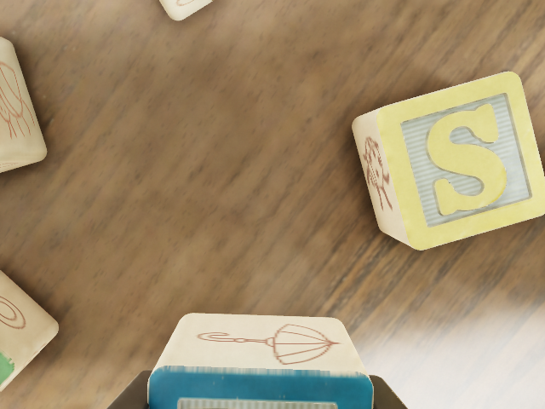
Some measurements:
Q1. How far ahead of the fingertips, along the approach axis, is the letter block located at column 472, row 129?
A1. Approx. 1.7 inches.

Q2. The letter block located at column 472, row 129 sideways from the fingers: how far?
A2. 1.7 inches to the right, roughly.

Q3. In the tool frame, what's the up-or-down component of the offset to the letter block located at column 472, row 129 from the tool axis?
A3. I'd say 1.2 inches up.

